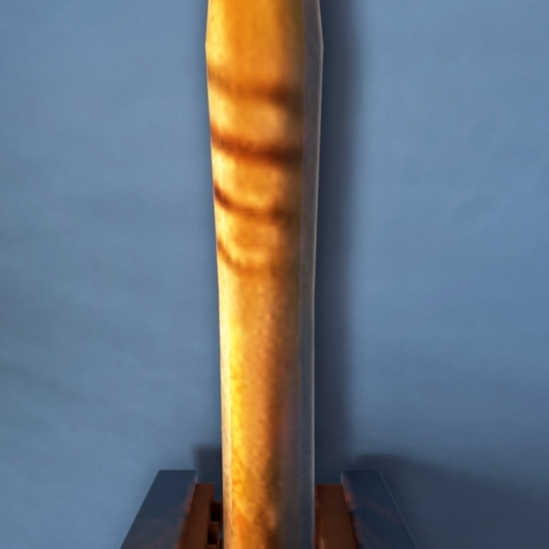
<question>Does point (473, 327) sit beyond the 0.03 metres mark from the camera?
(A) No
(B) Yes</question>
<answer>(B) Yes</answer>
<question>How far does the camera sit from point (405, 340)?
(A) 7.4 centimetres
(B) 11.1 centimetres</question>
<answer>(A) 7.4 centimetres</answer>
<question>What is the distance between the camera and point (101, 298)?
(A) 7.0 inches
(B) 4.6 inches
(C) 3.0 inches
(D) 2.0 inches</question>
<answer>(C) 3.0 inches</answer>
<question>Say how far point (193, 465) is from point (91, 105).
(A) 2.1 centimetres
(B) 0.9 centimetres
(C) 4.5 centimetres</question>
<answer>(C) 4.5 centimetres</answer>
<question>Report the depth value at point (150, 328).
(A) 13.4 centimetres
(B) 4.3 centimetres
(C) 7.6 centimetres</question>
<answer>(C) 7.6 centimetres</answer>
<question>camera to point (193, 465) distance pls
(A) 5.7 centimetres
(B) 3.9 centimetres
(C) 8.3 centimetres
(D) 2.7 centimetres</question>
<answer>(C) 8.3 centimetres</answer>
